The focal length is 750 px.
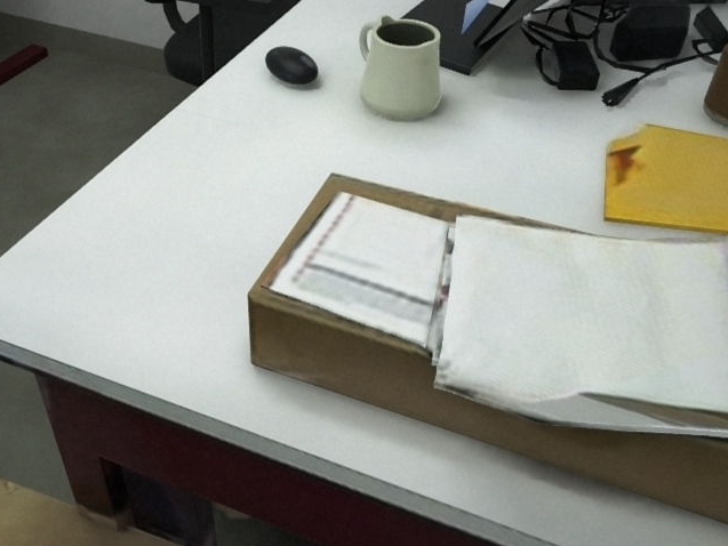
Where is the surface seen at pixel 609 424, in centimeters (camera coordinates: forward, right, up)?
(48.8, 15.1, -9.3)

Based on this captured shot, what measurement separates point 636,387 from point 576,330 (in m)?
0.055

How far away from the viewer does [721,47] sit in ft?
3.629

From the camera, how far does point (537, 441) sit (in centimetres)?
56.3

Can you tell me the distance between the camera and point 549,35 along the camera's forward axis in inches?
42.45

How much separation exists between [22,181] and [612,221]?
1735mm

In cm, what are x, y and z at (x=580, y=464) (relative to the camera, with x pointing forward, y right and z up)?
(56.4, 15.3, -13.6)

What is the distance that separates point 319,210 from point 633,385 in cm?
28.3

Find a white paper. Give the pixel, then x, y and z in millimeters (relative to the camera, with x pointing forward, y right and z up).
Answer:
(392,247), at (614, 23, 22)

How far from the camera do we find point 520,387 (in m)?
0.501

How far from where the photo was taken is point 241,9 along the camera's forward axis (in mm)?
1346

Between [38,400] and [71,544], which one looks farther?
[38,400]

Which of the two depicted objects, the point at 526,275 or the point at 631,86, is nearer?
the point at 526,275

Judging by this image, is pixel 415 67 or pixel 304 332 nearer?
pixel 304 332

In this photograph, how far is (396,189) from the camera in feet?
2.221

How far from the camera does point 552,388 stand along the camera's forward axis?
50.4 cm

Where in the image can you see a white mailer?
(573, 360)

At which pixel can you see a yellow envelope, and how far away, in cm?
[656,190], 83.5 cm

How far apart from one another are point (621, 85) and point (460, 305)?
1.897 feet

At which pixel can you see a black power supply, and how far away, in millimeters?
[653,38], 1047 millimeters

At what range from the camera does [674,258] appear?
2.008ft
